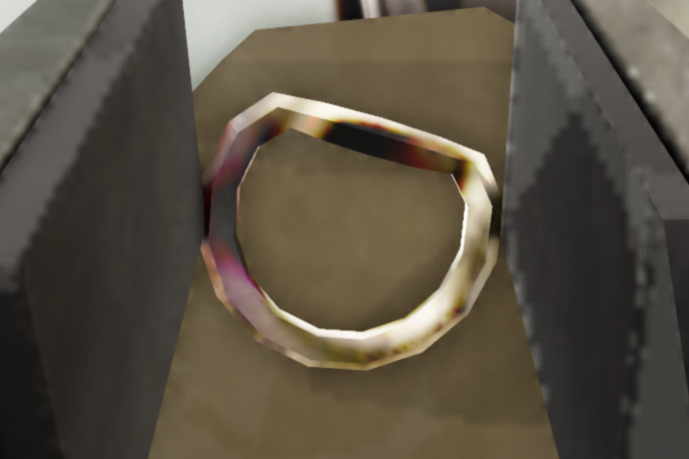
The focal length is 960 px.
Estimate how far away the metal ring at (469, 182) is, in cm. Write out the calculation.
True span: about 2.5 cm
Opposite edges: (203, 196), (482, 286)
Span in the image = sqrt((482 - 203)^2 + (286 - 196)^2) = 293 px
Depth = focal length * true span / span in the image = 960 * 2.5 / 293 = 8.2 cm
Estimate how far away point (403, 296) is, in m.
0.122
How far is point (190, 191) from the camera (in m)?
0.075
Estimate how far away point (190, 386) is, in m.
0.120
